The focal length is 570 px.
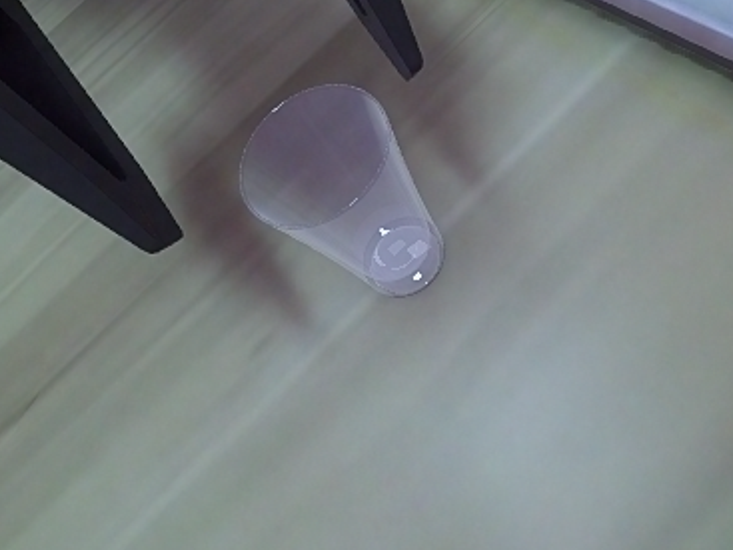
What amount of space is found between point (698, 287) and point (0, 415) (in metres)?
0.212

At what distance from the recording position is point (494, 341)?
14.1 centimetres

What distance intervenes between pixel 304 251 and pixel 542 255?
7.1cm

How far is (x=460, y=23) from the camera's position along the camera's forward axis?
184 millimetres

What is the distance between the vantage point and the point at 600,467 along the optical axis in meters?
0.121

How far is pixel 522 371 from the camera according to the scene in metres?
0.135

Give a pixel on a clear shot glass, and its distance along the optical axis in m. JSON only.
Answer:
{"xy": [332, 139], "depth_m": 0.133}

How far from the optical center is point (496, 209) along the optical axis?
0.154 m

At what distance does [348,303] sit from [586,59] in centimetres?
9.9

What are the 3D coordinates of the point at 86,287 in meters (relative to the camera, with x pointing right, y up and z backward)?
(-0.094, -0.004, -0.207)

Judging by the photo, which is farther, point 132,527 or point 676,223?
point 132,527

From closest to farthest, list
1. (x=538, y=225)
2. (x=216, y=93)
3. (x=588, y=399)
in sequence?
(x=588, y=399) < (x=538, y=225) < (x=216, y=93)

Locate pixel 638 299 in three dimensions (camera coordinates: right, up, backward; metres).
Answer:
(0.065, -0.006, -0.130)

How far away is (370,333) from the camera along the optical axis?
0.156 m

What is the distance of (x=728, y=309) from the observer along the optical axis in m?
0.121

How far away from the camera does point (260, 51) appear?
219 mm

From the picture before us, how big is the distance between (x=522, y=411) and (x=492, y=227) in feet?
0.162

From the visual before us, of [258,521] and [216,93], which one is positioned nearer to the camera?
[258,521]
